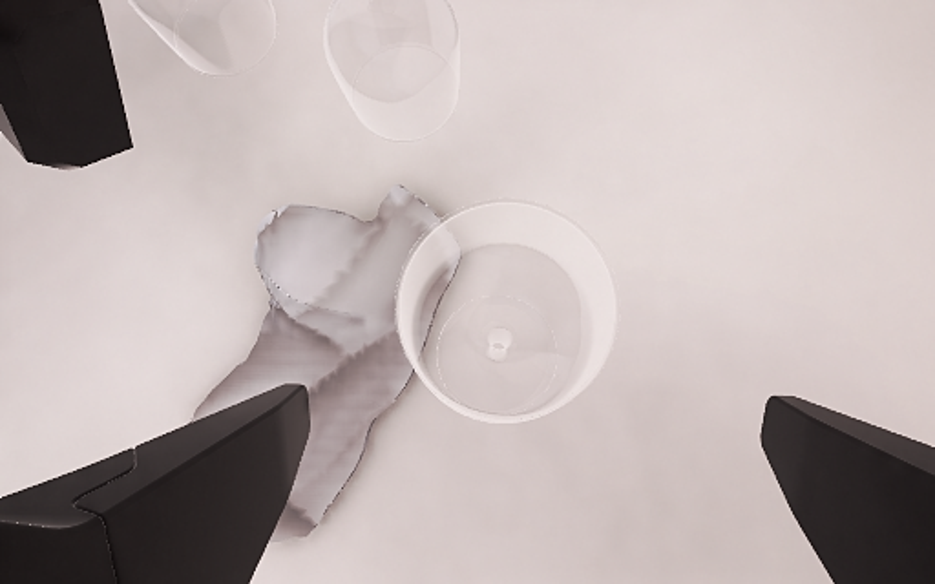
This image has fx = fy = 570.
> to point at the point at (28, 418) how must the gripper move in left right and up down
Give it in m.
left: 0.217 and down: 0.077
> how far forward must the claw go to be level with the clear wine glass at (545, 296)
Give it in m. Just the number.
0.085
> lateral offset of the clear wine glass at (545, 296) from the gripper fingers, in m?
right: 0.010
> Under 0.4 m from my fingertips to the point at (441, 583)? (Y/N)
Y
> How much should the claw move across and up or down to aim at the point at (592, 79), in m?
right: 0.042 and up: 0.073
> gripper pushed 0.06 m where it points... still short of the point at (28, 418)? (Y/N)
Y
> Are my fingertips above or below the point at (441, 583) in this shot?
above
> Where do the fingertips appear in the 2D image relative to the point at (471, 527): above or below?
above
